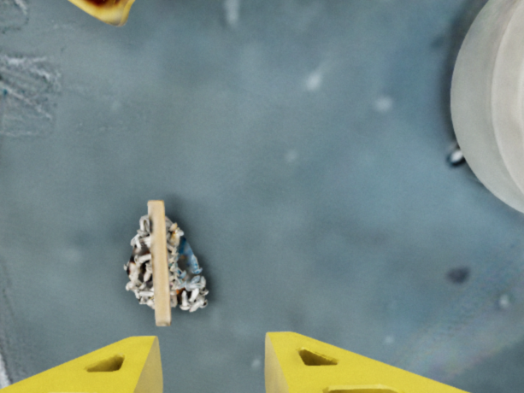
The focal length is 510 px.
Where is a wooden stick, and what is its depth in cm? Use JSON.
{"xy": [162, 317], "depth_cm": 18.1}
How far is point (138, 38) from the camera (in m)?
0.179
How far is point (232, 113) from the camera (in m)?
0.181
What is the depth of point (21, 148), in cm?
18.9
